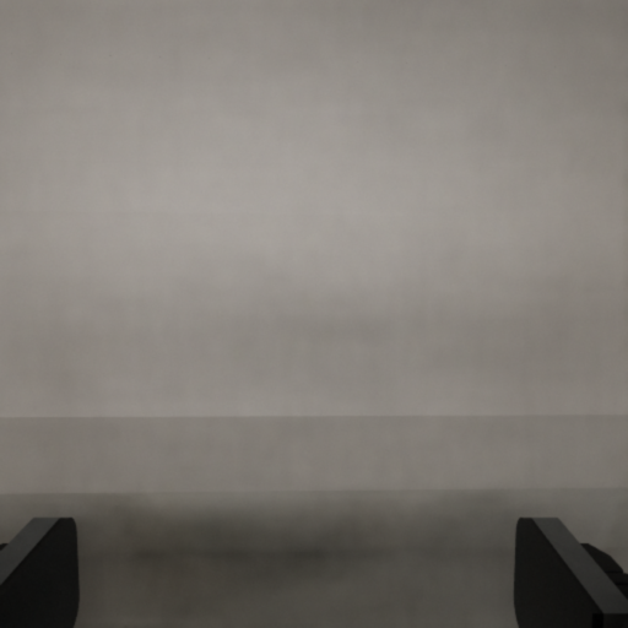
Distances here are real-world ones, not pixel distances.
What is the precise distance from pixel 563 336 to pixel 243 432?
7.5 centimetres

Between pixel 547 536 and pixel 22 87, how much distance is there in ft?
0.455

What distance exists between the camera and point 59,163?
0.503 ft

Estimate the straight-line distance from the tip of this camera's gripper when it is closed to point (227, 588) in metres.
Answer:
0.032

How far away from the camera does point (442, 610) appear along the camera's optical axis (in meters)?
0.169

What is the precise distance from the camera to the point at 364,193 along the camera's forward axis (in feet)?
0.516

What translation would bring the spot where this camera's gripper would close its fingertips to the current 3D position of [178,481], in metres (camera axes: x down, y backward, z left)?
(-0.011, -0.011, 0.026)

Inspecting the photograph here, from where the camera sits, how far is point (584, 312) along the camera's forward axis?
0.525 feet

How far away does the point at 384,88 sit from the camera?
0.512 feet

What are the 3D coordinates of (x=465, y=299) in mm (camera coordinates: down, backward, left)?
(-3, -158, -34)

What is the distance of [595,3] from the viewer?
15.7 cm

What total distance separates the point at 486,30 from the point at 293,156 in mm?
51

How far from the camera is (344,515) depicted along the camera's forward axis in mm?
160

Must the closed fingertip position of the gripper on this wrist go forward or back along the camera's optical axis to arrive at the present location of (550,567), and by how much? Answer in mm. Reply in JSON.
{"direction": "back", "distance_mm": 26}

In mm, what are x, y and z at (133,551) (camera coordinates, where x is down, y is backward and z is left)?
(55, -163, 42)

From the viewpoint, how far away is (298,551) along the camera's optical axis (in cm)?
16.6

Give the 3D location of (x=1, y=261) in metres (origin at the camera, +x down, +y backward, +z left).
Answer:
(-0.011, -0.153, 0.068)

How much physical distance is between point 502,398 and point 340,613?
0.212 ft

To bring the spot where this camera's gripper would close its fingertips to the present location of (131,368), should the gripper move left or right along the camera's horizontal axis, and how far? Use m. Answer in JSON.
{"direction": "left", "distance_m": 0.036}

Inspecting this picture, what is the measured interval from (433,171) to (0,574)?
11.5 centimetres

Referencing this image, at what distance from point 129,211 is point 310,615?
103 millimetres

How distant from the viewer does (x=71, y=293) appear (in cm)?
15.4
